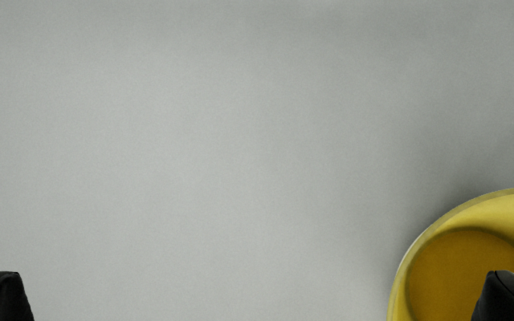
In the wrist-mounted camera's picture, how far above or below the tool's aim does the spot at x=119, y=307 appear?
down 9.3 centimeters
I need to line up with the spot at x=119, y=307. How far sideways?
left 6.0 centimeters
Looking down the gripper's axis, how far ahead of the tips is the spot at x=119, y=307?
9.4 centimeters
Where's the spot at x=217, y=138 relative to the claw, left or right?
left
Where is the spot at x=0, y=179 left-right relative to the gripper fingers, and how far?
left 11.9 centimeters
How much farther forward along the gripper's axis is the spot at x=0, y=179 than the fingertips?
13.4 centimeters
gripper pushed 7.4 centimeters where it points... still short of the spot at x=217, y=138? Reply YES or NO.
YES
